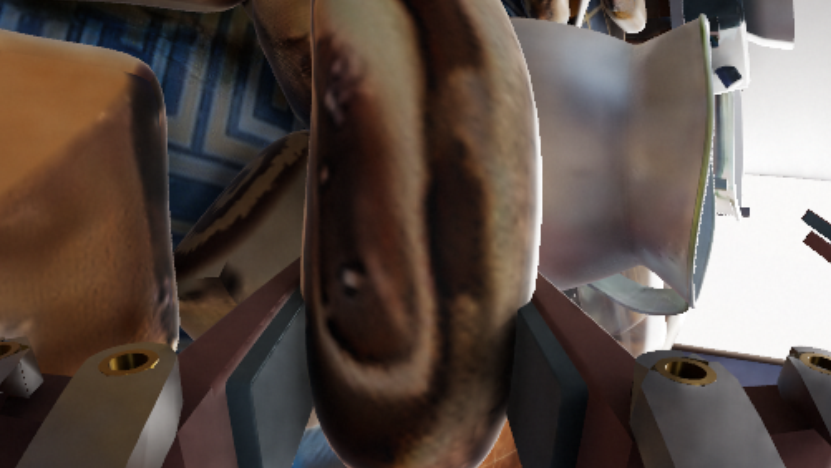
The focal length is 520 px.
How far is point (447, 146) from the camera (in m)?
0.071
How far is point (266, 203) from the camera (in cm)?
17.4
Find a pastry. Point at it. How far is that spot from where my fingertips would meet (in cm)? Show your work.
Where the fingertips would meet: at (411, 304), depth ~ 11.1 cm
Pastry: at (425, 92), depth ~ 7.0 cm
Forward = object depth - fingertip depth = 7.0 - 11.1 = -4.1 cm
Right of the fingertips ~ 0.2 cm
Down from the fingertips ~ -3.0 cm
Distance = sqrt(forward**2 + right**2 + down**2) = sqrt((-4.1)**2 + 0.2**2 + (-3.0)**2) = 5.1 cm
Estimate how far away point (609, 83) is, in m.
0.209
